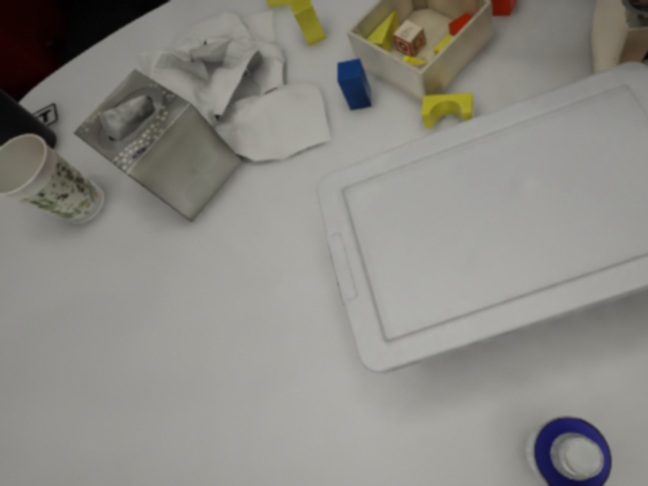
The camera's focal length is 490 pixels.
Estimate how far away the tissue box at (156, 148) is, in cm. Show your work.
Physical span ≈ 10.6 cm
Endpoints: (133, 179), (191, 104)
Span in pixels = √((191 - 133)² + (179 - 104)²) = 95 px
Distance from the camera = focal length × physical span / span in pixels = 490 × 10.6 / 95 = 54.7 cm
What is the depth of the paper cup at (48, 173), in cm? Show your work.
Physical span ≈ 7.8 cm
Endpoints: (36, 208), (56, 152)
Span in pixels = √((56 - 36)² + (208 - 152)²) = 59 px
Distance from the camera = focal length × physical span / span in pixels = 490 × 7.8 / 59 = 64.8 cm
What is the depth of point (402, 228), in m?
0.449
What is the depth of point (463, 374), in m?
0.502
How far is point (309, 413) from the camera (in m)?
0.523
